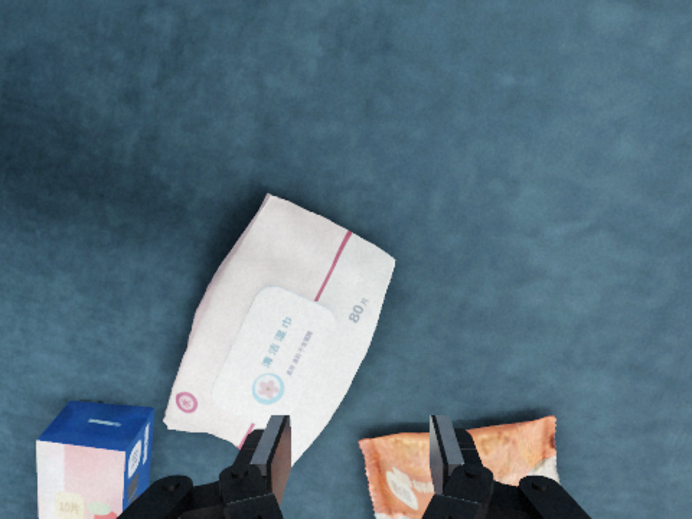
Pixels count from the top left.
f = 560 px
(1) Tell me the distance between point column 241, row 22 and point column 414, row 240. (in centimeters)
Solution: 16.1 centimeters.
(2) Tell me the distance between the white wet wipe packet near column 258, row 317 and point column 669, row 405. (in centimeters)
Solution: 28.8 centimeters.
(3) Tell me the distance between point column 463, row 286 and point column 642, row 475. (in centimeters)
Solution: 20.1 centimeters.
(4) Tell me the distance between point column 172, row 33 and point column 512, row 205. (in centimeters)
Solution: 22.2 centimeters.
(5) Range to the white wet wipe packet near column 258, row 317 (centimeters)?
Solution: 34.3 centimeters.
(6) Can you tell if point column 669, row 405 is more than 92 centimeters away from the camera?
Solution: No.
